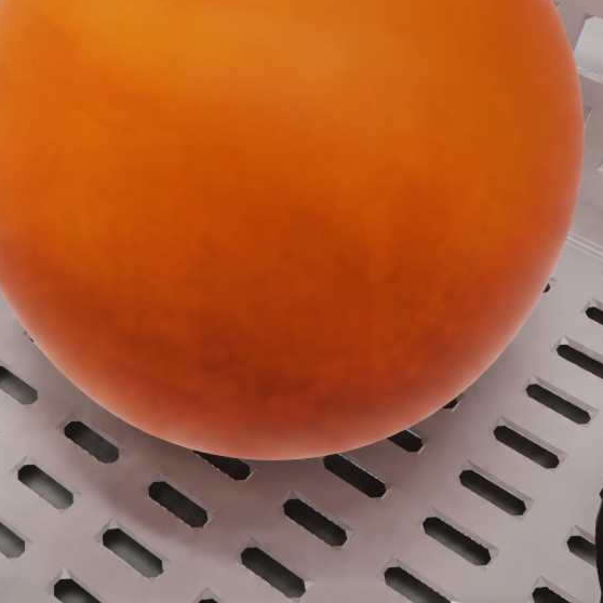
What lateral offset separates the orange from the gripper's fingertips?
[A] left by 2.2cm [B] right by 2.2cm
B
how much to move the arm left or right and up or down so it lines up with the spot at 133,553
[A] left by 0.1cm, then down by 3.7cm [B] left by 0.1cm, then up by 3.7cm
A
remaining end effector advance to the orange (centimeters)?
1.4cm
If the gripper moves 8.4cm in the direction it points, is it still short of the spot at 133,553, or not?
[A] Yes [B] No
B
